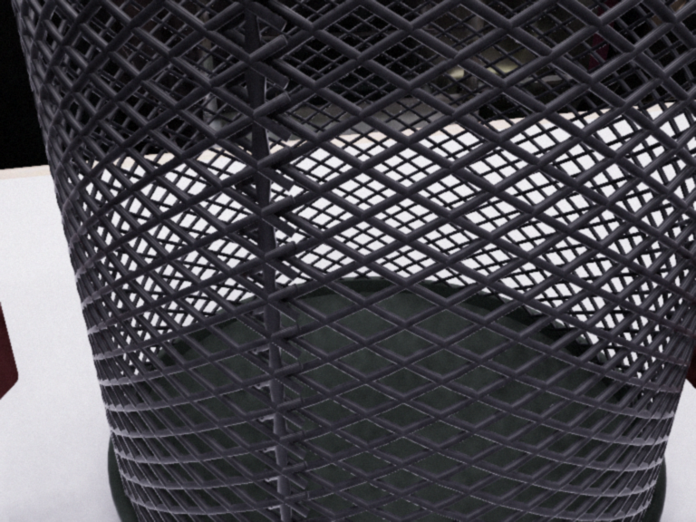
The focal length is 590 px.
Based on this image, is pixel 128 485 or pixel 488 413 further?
pixel 488 413

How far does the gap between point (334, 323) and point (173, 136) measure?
67 mm

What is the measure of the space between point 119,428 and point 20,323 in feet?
0.26

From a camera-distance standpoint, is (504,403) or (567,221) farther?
(567,221)

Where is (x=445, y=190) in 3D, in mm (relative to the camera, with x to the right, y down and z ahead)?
(20, -14, 122)

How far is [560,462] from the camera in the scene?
0.177ft

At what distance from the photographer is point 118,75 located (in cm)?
8.7

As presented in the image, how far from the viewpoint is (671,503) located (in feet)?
0.28

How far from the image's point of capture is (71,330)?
12.8 centimetres

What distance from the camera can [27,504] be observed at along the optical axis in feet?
0.28

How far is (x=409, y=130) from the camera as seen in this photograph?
15.22 inches

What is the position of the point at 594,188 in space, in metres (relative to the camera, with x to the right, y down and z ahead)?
(0.041, -0.012, 0.100)

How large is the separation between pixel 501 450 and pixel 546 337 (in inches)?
1.37

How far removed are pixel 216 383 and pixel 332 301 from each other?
1.39 inches

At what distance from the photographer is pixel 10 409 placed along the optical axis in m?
0.10

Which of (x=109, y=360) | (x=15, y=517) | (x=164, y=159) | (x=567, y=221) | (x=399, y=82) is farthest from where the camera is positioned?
(x=164, y=159)

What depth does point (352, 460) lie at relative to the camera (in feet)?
0.29

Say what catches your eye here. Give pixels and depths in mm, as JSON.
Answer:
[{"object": "black mesh cup", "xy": [275, 446], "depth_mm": 52}]
